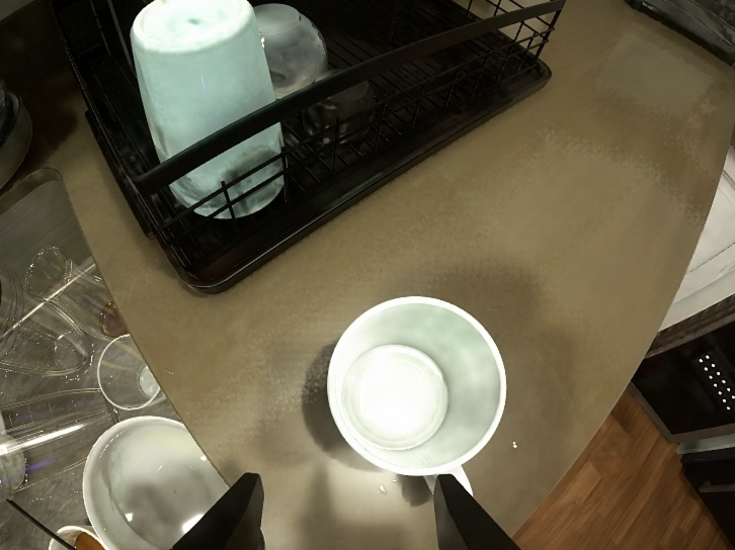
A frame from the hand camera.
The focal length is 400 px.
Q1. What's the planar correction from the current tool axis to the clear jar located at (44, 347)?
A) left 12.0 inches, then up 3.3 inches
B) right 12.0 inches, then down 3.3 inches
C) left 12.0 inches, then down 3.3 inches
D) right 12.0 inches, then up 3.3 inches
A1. C

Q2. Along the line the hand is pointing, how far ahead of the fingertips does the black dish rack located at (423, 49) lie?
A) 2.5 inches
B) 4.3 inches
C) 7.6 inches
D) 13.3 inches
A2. C

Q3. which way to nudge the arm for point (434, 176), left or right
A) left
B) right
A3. B

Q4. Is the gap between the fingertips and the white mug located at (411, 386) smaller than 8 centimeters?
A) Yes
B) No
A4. B

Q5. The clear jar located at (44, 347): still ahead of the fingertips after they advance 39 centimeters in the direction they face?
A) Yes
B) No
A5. B

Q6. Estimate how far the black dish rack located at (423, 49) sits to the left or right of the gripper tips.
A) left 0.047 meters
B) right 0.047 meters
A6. B

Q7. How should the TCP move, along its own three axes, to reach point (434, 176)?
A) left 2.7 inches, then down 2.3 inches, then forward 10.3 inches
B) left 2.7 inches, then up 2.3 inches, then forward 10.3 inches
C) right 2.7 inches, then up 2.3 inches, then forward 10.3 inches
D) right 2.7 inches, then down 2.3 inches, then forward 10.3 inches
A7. C

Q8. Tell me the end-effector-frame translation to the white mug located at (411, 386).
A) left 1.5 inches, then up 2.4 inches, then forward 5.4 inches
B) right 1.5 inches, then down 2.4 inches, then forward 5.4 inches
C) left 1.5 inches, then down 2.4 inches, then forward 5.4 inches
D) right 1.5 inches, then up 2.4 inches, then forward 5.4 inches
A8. B

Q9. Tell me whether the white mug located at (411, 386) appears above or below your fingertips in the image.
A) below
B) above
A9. B

